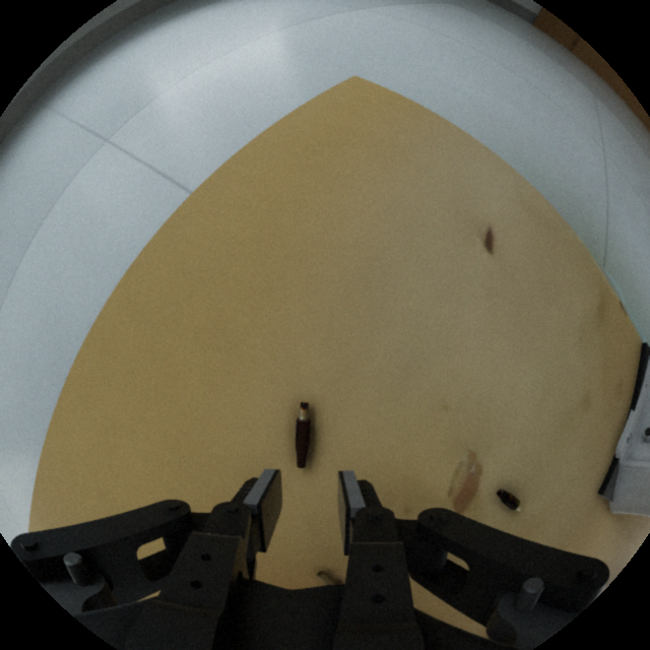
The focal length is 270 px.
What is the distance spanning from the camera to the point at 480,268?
177mm

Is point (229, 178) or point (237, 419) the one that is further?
point (229, 178)

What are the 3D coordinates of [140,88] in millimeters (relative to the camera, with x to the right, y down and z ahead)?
(-294, -376, 227)

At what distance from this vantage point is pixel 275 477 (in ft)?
0.315

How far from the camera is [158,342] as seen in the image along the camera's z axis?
16.7cm

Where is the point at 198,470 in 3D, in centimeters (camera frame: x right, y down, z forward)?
(-8.9, 10.3, 15.4)

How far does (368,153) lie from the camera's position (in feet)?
0.630

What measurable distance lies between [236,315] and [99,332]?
13.2 centimetres

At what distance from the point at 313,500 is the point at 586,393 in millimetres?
266

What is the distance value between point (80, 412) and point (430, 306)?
305 millimetres

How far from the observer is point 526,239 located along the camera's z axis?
183 mm

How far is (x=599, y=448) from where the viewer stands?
0.498 ft

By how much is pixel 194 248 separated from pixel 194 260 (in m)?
0.010

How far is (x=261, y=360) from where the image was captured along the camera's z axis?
0.545 feet

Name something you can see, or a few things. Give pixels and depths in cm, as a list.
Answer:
- barrel plug (302,457): 15.0 cm

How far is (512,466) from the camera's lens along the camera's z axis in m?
0.154

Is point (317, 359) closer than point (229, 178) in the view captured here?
Yes
